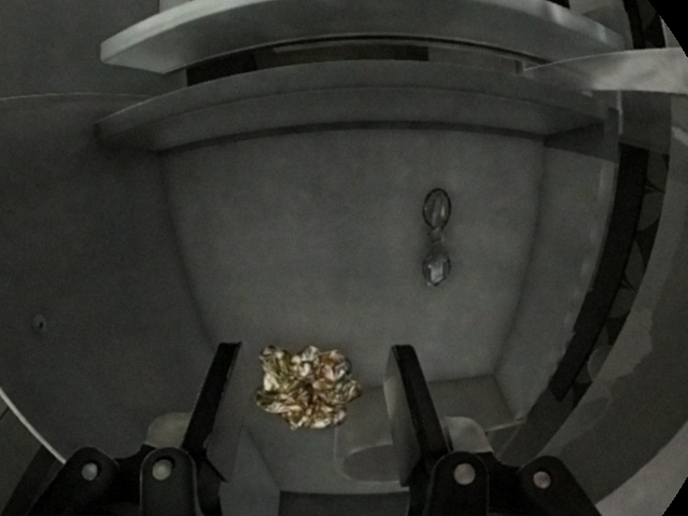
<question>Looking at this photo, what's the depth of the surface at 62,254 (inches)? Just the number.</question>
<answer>4.1</answer>
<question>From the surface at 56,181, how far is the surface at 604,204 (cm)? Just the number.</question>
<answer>33.7</answer>
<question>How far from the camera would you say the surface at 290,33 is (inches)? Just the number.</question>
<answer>5.8</answer>
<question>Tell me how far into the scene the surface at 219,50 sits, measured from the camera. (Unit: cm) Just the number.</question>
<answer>15.1</answer>
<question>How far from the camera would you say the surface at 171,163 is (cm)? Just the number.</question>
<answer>20.1</answer>
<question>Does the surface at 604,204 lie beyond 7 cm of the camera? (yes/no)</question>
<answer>yes</answer>
